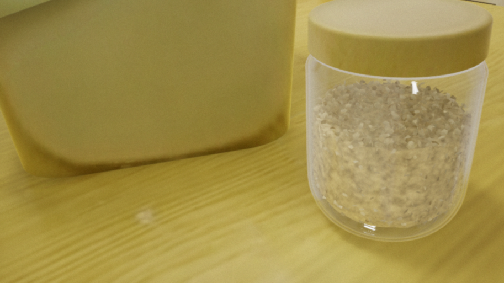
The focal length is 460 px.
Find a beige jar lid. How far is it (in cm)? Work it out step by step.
Position in the image: (342, 26)
Opposite edges: (308, 35), (491, 35)
Size in the image = 491 - 308 = 183 px
Physical size ~ 7.6 cm
Depth = focal length * physical size / size in the image = 460 * 7.6 / 183 = 19.1 cm
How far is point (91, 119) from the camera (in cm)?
28.4
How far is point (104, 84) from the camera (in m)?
0.274
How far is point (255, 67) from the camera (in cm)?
29.5
